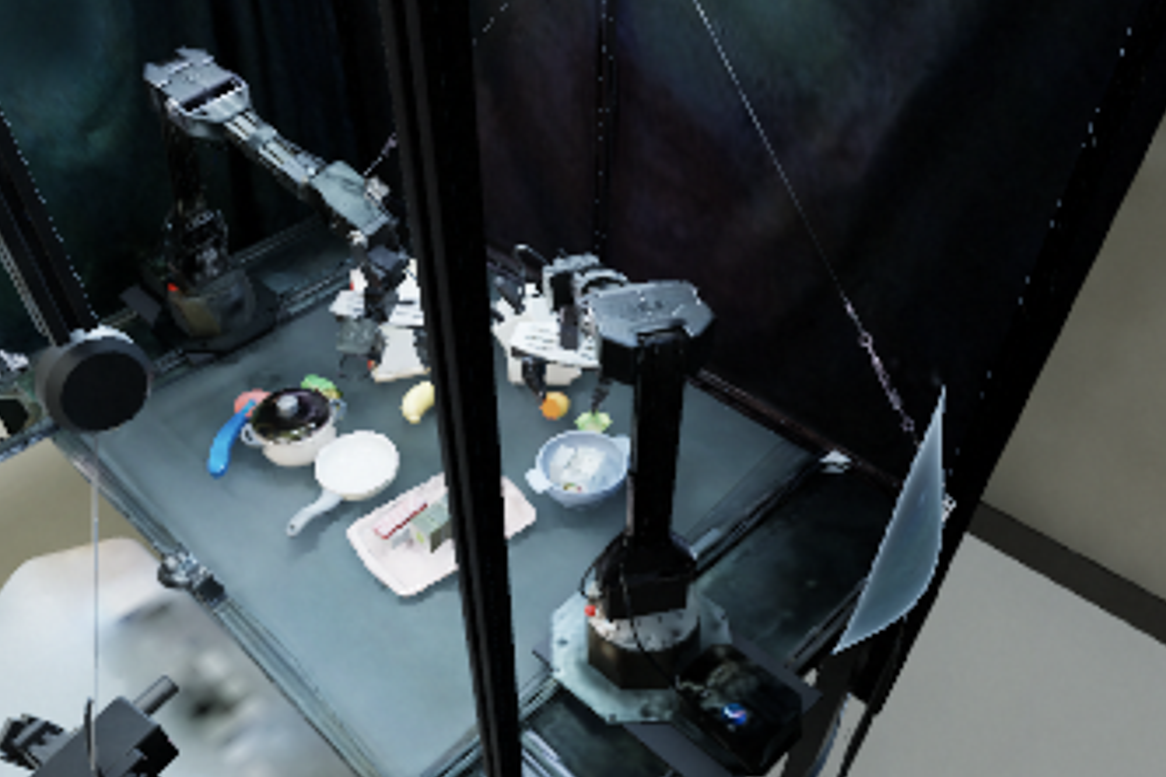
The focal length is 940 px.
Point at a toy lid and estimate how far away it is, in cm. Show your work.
Pixel: (274, 411)
Opposite edges: (249, 416), (328, 416)
Apparent size = 328 - 249 = 79 px
Physical size ≈ 11.2 cm
Distance from the camera = focal length · physical size / apparent size = 940 · 11.2 / 79 = 133.3 cm
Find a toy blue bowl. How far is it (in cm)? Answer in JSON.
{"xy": [586, 439], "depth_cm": 129.7}
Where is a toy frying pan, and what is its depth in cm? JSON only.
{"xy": [344, 463], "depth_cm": 134.7}
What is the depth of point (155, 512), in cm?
130.8
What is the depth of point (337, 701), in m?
1.092
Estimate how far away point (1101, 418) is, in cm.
179.4
